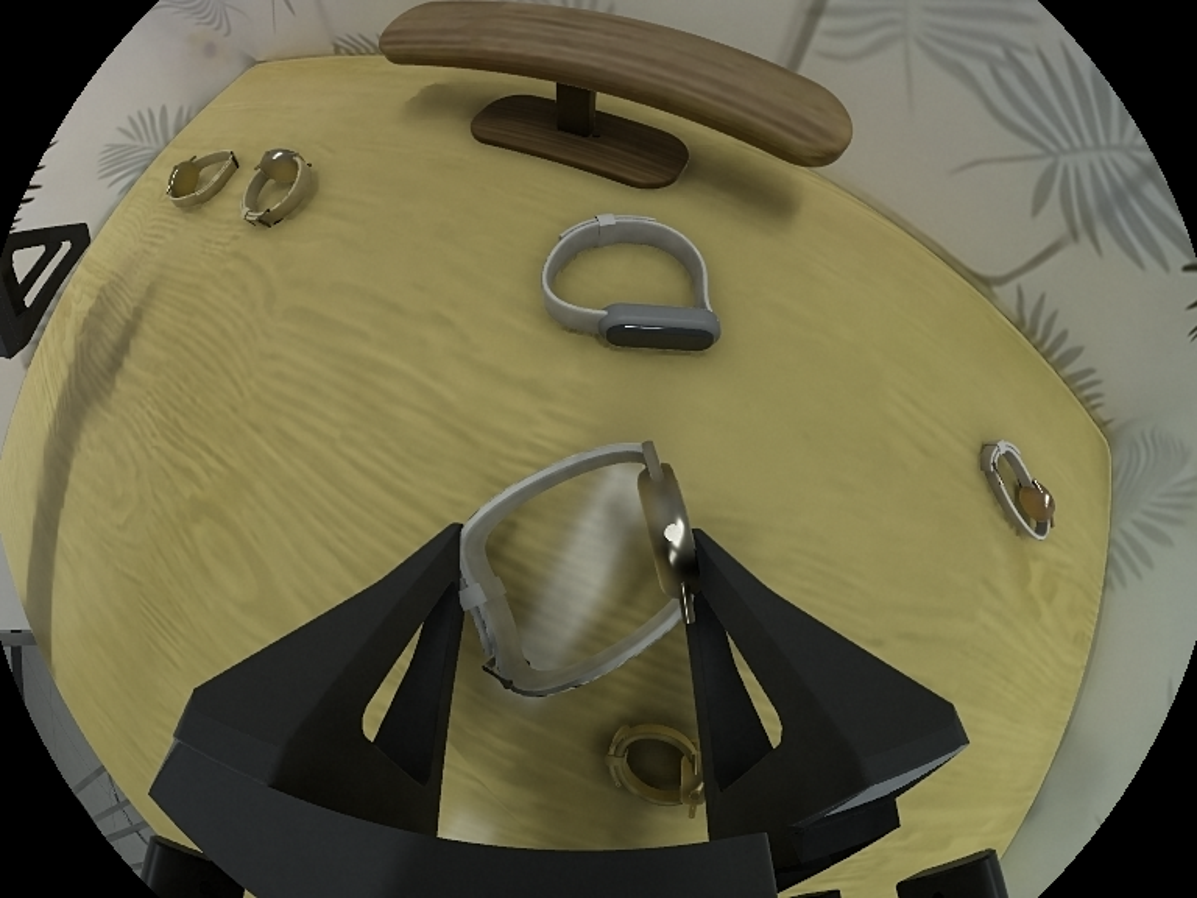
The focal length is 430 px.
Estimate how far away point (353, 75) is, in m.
0.228
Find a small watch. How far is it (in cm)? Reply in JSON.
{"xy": [691, 753], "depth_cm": 12.5}
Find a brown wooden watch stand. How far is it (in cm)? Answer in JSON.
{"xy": [702, 97], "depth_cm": 13.6}
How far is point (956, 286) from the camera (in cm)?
20.1
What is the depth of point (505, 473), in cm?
16.1
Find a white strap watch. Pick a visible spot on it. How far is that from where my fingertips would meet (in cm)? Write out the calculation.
Where the fingertips would meet: at (575, 545), depth ≈ 10.7 cm
White strap watch: at (681, 586), depth ≈ 8.8 cm
Ahead = object depth - fingertip depth = 8.8 - 10.7 = -1.9 cm
Right of the fingertips ≈ 2.3 cm
Down from the fingertips ≈ 0.5 cm
Straight-line distance = √(ahead² + right² + down²) = √((-1.9)² + 2.3² + 0.5²) = 3.0 cm
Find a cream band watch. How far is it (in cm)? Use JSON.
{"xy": [189, 180], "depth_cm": 18.5}
